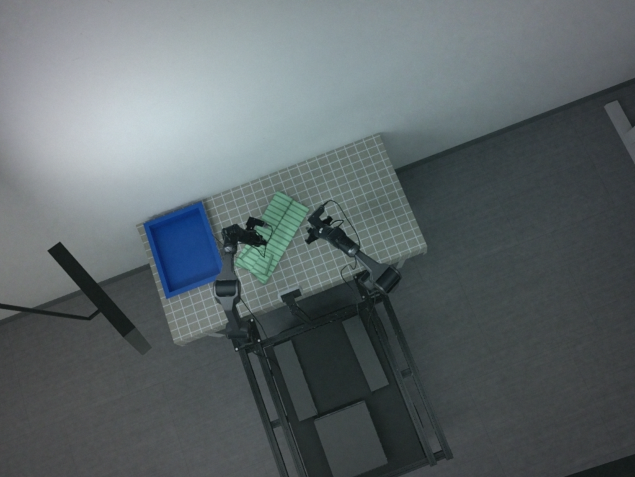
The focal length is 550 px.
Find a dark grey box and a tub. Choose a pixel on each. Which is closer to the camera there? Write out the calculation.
Dark grey box: pixel (355, 424), depth ≈ 229.4 cm
Tub: pixel (196, 254), depth ≈ 253.8 cm
Depths: 229.4 < 253.8
Answer: dark grey box
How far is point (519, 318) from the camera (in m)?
3.116
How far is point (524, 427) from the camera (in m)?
2.993
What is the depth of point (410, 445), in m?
2.328
